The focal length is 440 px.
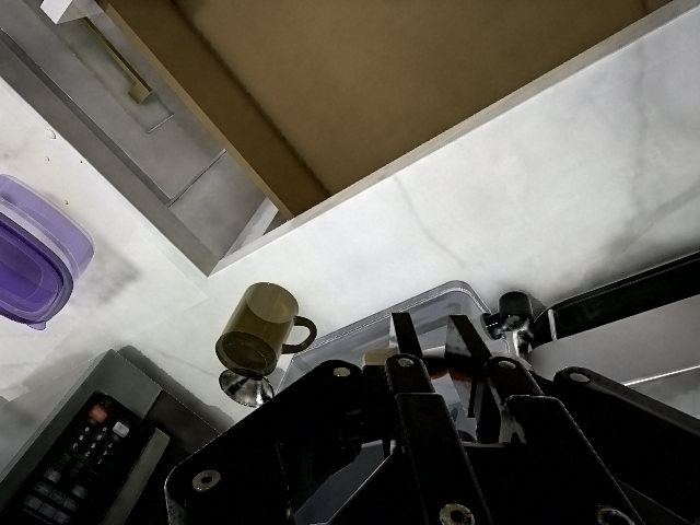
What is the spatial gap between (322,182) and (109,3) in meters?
0.33

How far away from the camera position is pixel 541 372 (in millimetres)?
384

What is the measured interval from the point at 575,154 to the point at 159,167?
47.2 centimetres

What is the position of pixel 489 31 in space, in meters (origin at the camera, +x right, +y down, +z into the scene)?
(0.158, -0.262, 0.492)

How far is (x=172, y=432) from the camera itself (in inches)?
25.73

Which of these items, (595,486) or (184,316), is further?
(184,316)

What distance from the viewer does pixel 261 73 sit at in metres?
0.57

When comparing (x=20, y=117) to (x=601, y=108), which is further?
(x=20, y=117)

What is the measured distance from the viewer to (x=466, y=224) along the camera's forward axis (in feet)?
1.38

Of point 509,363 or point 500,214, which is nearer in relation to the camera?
point 509,363

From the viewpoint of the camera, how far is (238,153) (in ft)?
1.74

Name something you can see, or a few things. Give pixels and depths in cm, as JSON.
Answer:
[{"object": "amber mug", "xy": [258, 346], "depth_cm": 45.4}, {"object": "purple plastic container", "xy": [37, 223], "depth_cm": 47.0}]

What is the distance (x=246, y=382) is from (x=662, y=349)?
19.81 inches

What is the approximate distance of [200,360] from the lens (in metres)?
0.65

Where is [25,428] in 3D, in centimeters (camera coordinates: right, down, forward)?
(-43.9, 22.4, 59.0)

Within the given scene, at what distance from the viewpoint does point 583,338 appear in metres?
0.38

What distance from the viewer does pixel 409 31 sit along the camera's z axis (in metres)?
0.51

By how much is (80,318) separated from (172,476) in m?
0.67
